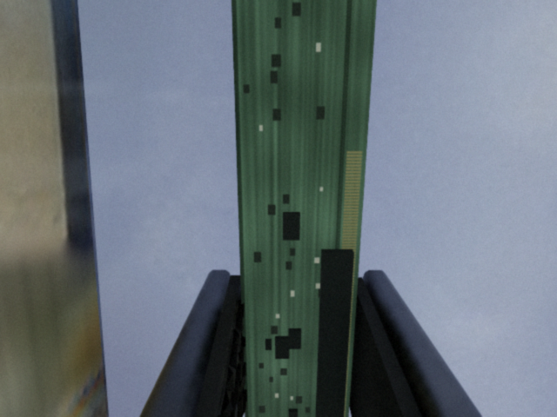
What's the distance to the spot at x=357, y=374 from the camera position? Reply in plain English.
From the lens, the spot at x=357, y=374 is about 2.6 inches away.
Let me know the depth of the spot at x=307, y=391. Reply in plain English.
The camera sees the spot at x=307, y=391 at a depth of 2.8 inches.
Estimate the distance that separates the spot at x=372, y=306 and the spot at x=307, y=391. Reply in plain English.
The spot at x=372, y=306 and the spot at x=307, y=391 sit about 0.9 inches from each other.
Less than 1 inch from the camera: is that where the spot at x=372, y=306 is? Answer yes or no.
no
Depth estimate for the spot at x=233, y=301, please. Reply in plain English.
From the viewpoint of this photo, the spot at x=233, y=301 is 2.4 inches away.
